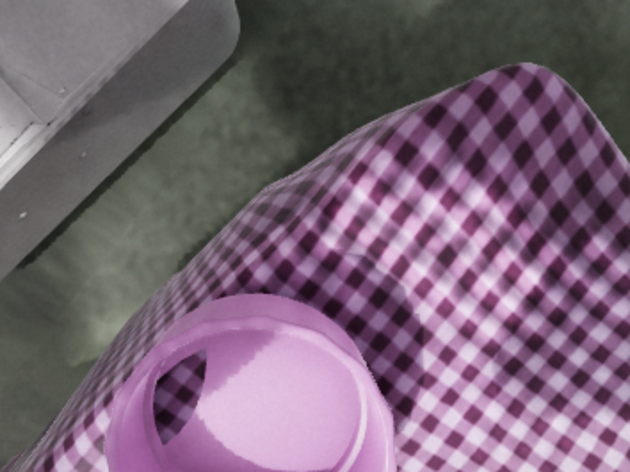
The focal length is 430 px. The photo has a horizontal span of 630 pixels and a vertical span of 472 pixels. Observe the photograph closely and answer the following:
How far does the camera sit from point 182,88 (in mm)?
434

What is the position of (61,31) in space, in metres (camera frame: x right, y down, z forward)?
(-0.179, -0.144, 0.286)

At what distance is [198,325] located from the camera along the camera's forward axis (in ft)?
0.32

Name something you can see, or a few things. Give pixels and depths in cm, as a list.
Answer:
- pink plastic container (323, 430): 12.6 cm

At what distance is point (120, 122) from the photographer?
1.234ft

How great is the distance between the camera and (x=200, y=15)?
1.071 ft

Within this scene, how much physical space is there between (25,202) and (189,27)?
0.674 ft

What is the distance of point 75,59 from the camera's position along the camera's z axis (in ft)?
0.95

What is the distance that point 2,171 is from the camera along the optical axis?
0.30 metres

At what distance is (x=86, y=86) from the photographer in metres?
0.29

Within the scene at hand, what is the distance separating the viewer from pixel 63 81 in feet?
0.96

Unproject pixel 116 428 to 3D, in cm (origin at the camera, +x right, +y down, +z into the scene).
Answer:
(-4.7, 4.5, 9.8)
